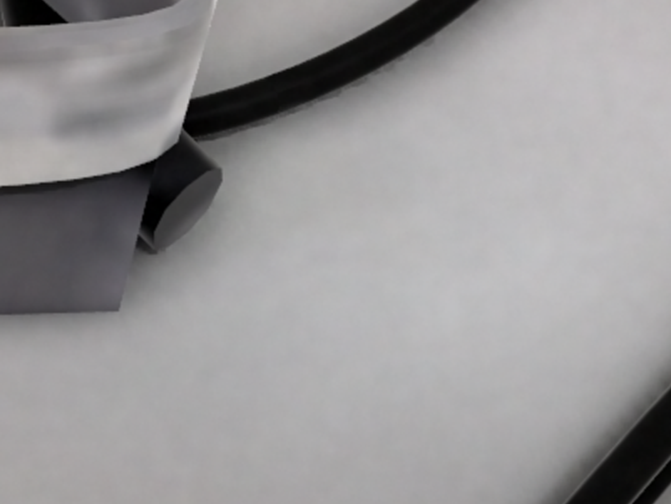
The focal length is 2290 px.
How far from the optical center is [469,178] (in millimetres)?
310

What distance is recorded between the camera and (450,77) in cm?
31.7

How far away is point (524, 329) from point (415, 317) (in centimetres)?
1.5

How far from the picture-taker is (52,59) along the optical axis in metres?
0.244

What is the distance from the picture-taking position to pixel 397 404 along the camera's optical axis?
29.1cm

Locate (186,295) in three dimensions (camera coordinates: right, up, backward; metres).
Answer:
(-0.019, -0.006, -0.292)

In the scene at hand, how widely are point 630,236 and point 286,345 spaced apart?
0.169 feet

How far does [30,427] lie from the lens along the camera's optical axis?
279 mm

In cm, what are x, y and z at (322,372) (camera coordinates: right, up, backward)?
(-0.2, -1.5, -29.1)

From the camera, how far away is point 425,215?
0.306 m

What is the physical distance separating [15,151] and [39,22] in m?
0.035

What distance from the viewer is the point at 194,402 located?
285mm

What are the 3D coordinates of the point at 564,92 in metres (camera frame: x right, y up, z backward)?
(0.032, 0.022, -0.320)

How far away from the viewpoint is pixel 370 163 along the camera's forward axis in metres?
0.308

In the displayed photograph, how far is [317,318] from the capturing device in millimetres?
294
